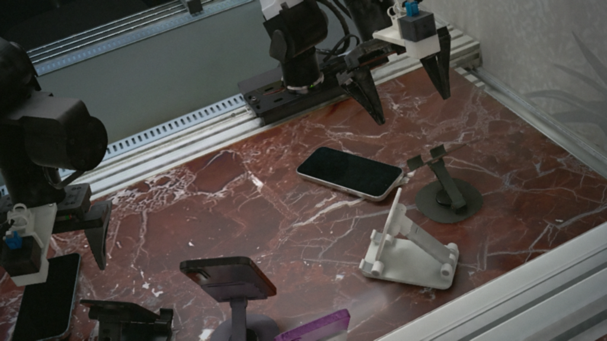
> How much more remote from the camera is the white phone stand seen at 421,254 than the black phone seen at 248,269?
about 0.153 metres
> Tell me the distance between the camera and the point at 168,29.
about 1.426 metres
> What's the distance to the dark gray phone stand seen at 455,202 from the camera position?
about 0.847 metres
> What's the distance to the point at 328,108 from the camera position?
about 1.087 metres
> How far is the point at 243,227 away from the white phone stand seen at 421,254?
about 0.248 metres
